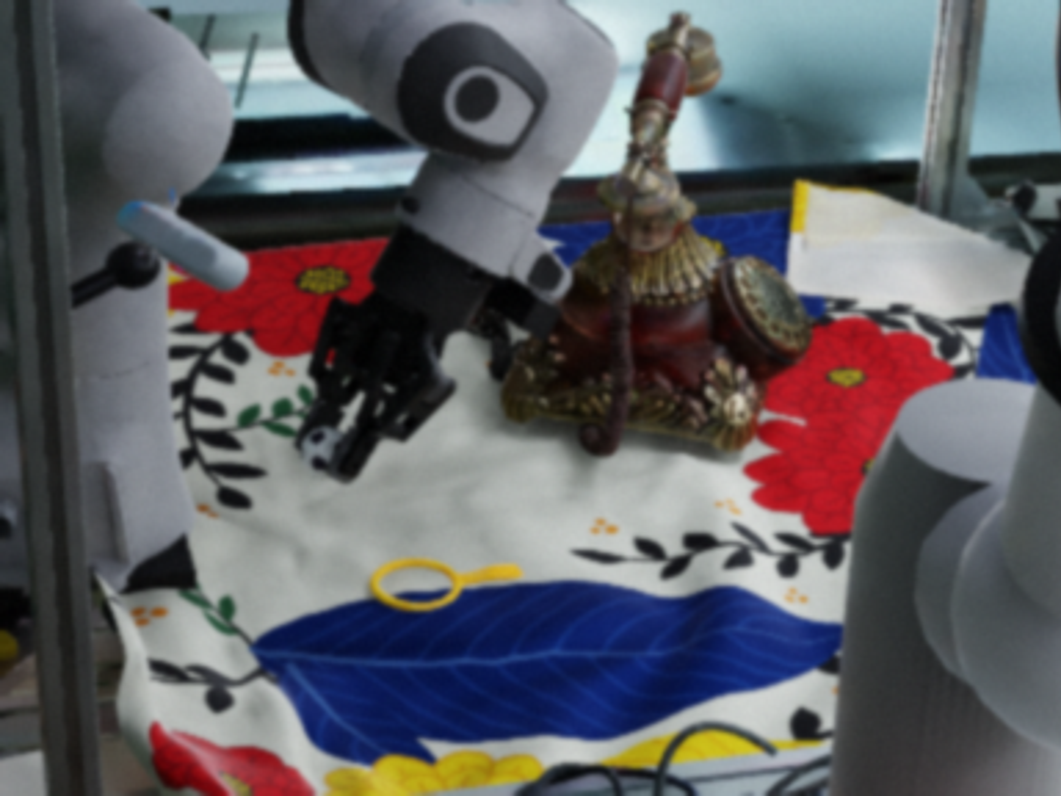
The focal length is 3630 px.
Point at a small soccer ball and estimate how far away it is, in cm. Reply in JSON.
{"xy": [319, 454], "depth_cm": 244.3}
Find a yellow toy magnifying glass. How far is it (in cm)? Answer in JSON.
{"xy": [421, 562], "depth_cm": 246.4}
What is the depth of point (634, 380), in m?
2.603
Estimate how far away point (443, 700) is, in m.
2.334
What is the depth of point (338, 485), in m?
2.550
